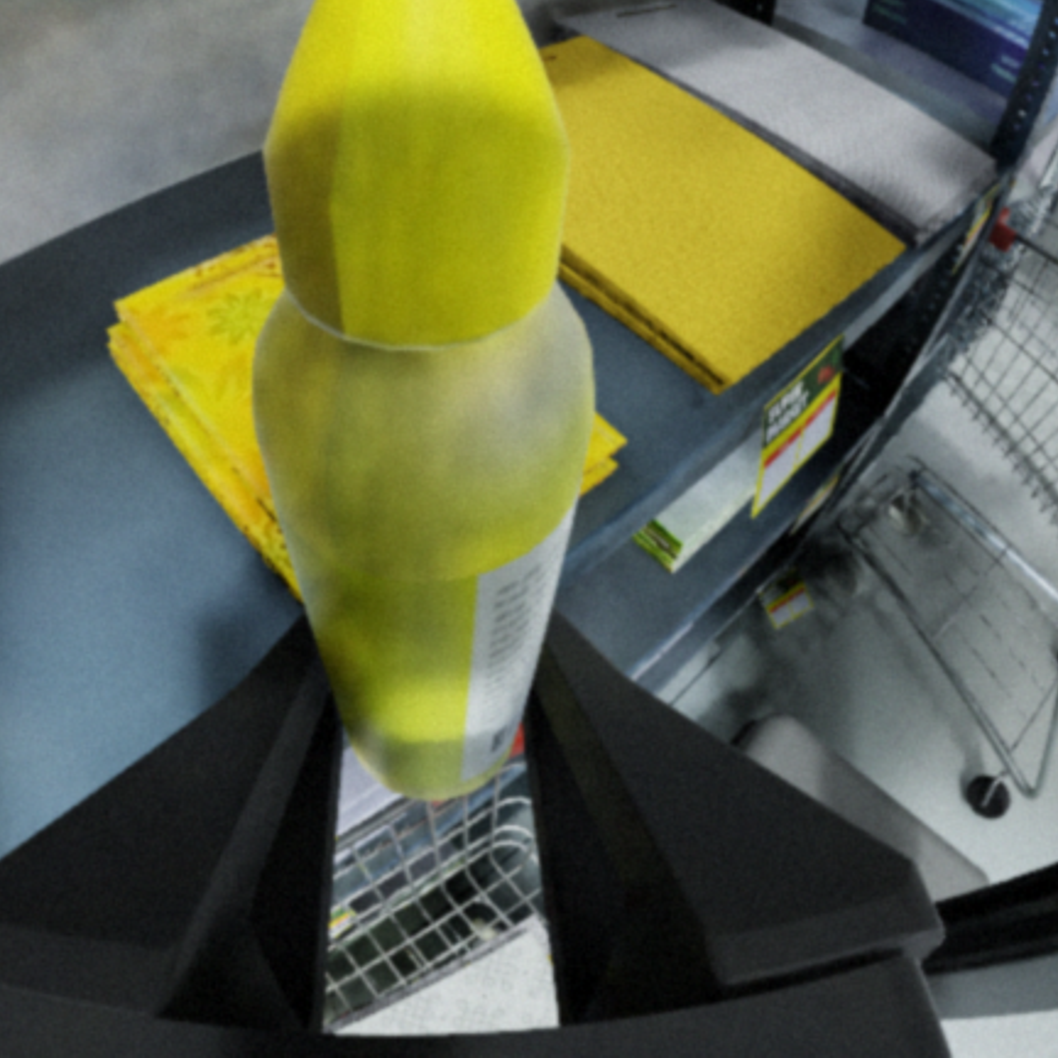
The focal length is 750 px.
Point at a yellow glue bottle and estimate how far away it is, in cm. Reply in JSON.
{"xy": [432, 689], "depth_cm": 7.7}
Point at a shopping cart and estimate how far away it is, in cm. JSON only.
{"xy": [904, 520], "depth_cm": 128.9}
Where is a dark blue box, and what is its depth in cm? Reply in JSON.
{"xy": [988, 42], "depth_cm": 62.6}
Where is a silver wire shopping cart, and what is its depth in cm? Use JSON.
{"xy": [373, 824], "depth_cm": 32.9}
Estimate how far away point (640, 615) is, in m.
0.70
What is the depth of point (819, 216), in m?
0.41
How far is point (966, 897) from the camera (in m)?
0.53
